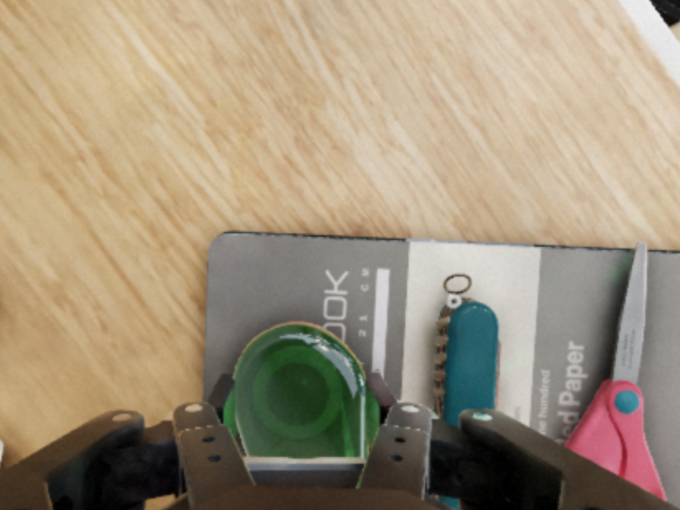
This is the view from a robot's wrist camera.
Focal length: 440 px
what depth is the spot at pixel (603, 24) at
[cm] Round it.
Seen from the camera, the spot at pixel (603, 24) lies at a depth of 20 cm.
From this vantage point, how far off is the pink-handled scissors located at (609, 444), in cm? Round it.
In this image, the depth of the pink-handled scissors located at (609, 444) is roughly 19 cm.
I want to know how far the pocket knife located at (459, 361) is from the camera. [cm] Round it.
The camera is separated from the pocket knife located at (459, 361) by 18 cm.
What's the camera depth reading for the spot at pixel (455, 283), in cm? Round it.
Along the camera's viewing axis, the spot at pixel (455, 283) is 19 cm out.
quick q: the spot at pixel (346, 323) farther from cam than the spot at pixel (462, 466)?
yes
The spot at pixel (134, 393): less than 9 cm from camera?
no
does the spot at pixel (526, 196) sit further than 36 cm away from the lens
no
